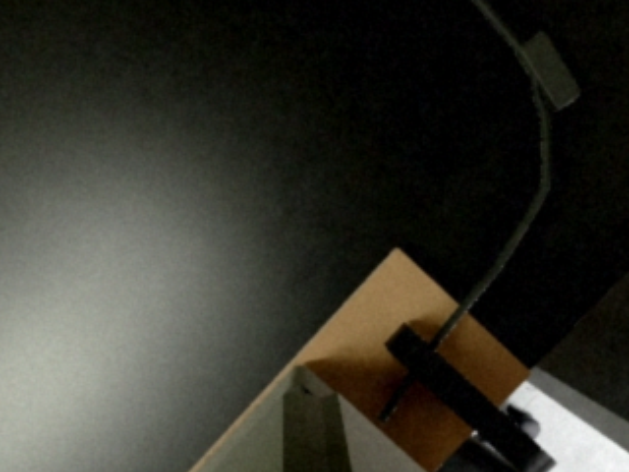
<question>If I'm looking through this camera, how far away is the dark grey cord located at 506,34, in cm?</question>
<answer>22.2 centimeters</answer>
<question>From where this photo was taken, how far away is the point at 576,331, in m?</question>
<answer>0.556 meters</answer>
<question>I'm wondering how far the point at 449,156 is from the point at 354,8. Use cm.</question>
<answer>6.7 centimeters</answer>
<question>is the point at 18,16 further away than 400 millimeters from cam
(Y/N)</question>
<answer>N</answer>
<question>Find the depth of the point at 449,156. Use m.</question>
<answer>0.227 meters</answer>
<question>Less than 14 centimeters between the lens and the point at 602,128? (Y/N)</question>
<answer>N</answer>
